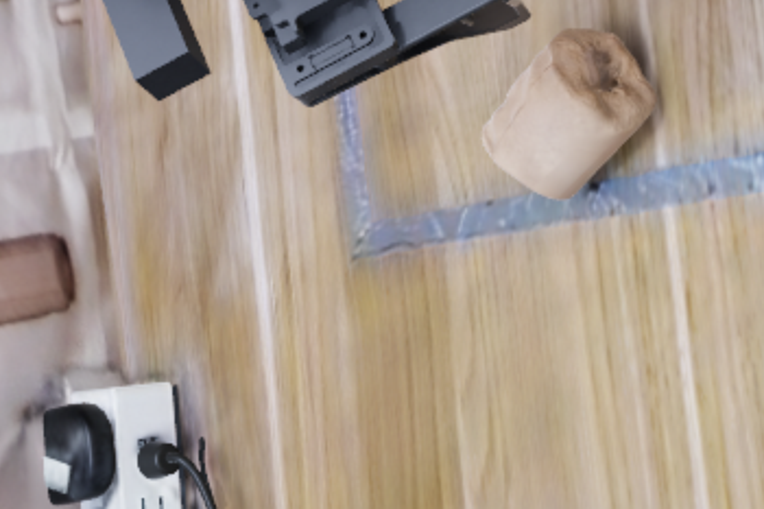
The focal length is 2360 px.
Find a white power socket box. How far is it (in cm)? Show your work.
Position in the image: (147, 451)
Endpoints: (44, 445), (205, 445)
Apparent span = 205 − 44 = 161 px
Real span ≈ 10.0 cm
Depth = focal length × real span ÷ apparent span = 2360 × 10.0 ÷ 161 = 146.6 cm
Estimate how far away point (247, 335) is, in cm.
142.5
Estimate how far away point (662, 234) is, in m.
1.170
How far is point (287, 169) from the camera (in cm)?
140.0
